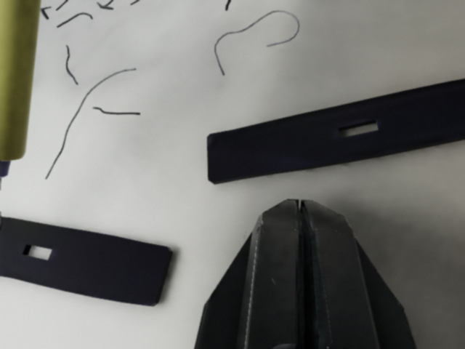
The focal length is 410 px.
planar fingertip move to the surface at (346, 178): Right: 1.4 centimeters and up: 0.1 centimeters.
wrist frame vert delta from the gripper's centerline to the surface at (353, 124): Up: 1.4 centimeters.
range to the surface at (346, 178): 11.8 centimeters.
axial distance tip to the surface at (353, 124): 2.3 centimeters.
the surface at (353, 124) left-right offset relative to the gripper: Right: 1.6 centimeters.
